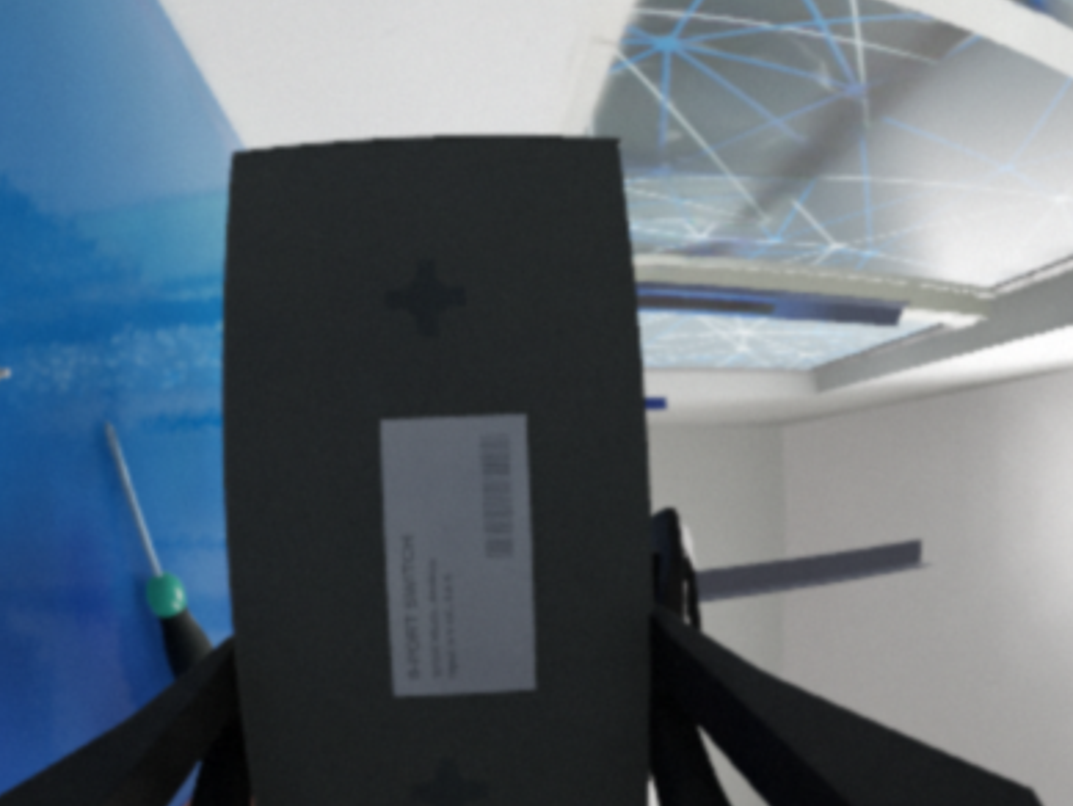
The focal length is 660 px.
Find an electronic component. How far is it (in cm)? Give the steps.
Pixel: (412, 685)
Opposite edges: (232, 540), (650, 524)
Apparent size = √((650 − 232)² + (540 − 524)²) = 418 px
Physical size ≈ 6.8 cm
Distance from the camera = focal length × physical size ÷ apparent size = 660 × 6.8 ÷ 418 = 10.7 cm
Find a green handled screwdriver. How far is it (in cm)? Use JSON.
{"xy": [186, 644], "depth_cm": 27.2}
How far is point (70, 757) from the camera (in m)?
0.064
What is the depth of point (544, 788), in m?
0.102
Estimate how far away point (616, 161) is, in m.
0.106
